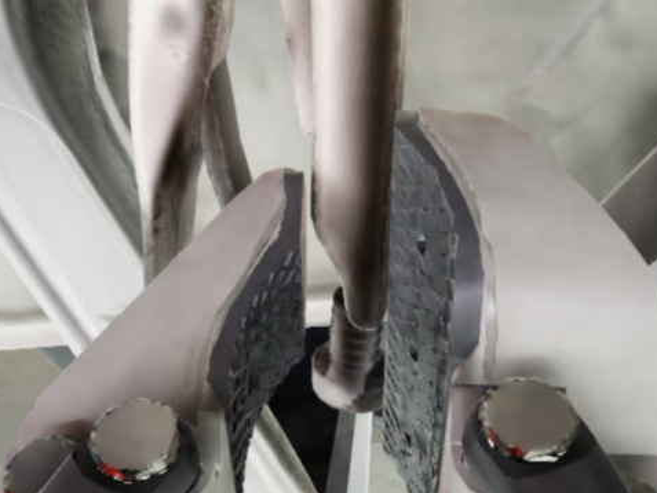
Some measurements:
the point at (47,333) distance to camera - 23.8 centimeters
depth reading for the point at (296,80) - 11.8 centimeters
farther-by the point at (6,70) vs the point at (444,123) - 5.6 centimeters
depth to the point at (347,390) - 14.2 centimeters
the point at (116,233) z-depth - 18.7 centimeters
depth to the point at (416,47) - 16.4 centimeters
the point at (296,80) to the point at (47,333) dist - 14.2 centimeters
